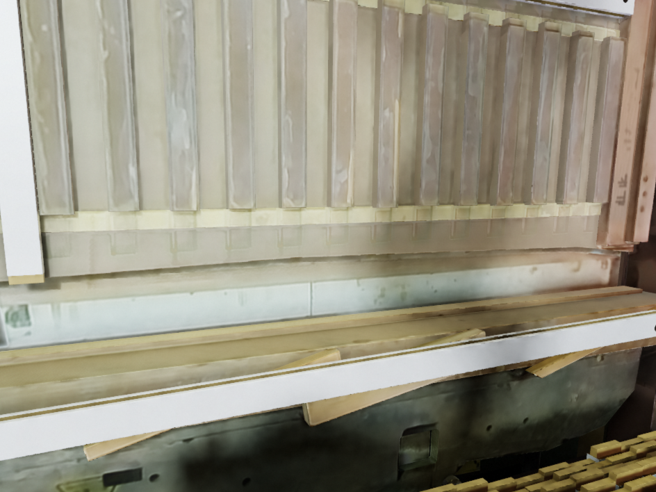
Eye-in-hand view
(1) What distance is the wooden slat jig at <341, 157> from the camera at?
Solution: 16.4 in.
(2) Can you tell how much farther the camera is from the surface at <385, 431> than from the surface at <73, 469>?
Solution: 4.6 in.
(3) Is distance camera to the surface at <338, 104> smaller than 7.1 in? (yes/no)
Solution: No.
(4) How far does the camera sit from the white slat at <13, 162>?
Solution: 12.2 in.
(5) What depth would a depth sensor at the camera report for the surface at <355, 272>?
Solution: 18.6 in.
